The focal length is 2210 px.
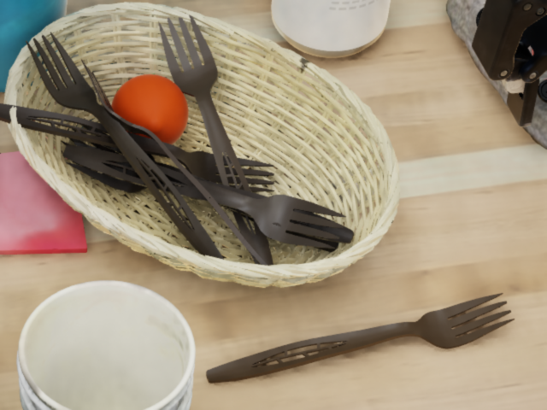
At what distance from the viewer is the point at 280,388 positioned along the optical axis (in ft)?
3.746

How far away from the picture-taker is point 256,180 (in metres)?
1.220

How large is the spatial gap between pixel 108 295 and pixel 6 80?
263mm

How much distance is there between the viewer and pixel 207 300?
117.7 cm

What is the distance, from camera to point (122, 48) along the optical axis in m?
1.250

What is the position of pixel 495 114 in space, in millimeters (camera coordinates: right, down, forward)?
(129, -53, 1282)

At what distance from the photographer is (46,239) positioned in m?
1.192

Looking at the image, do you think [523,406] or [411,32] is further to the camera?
[411,32]

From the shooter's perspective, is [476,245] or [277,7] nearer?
[476,245]

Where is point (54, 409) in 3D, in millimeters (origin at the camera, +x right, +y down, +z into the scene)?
(-98, 92, 990)

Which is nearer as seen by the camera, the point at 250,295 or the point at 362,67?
the point at 250,295

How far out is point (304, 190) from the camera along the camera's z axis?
1.220 metres

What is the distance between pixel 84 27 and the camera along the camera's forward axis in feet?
4.063

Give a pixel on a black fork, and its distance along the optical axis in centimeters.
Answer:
(435, 327), 117.2 centimeters

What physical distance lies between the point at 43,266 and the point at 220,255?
0.097 metres

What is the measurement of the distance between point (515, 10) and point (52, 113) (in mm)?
253

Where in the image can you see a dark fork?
[80,93]

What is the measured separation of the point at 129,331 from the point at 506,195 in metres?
0.287

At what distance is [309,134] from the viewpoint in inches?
48.11
